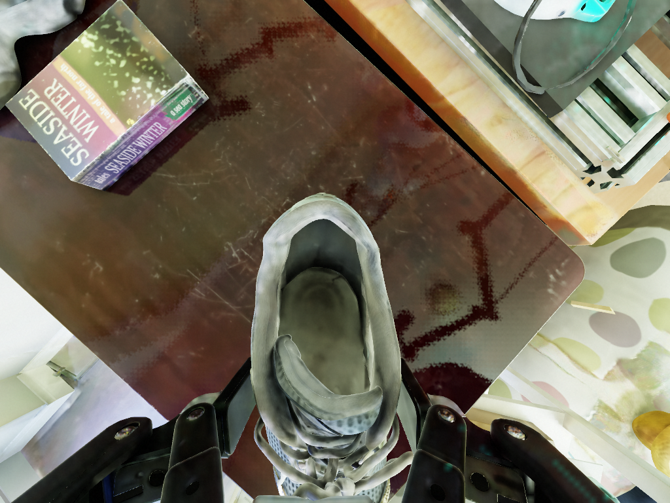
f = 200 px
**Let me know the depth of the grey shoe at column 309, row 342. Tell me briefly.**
Approximately 0.164 m.

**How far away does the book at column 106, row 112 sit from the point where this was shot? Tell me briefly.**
0.211 m from the camera.

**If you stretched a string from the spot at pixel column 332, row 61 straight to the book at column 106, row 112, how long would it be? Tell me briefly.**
About 0.256 m, straight-line.

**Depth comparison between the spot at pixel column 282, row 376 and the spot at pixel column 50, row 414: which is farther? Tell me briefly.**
That's the spot at pixel column 50, row 414.

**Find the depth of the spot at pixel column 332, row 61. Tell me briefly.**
0.246 m or so.

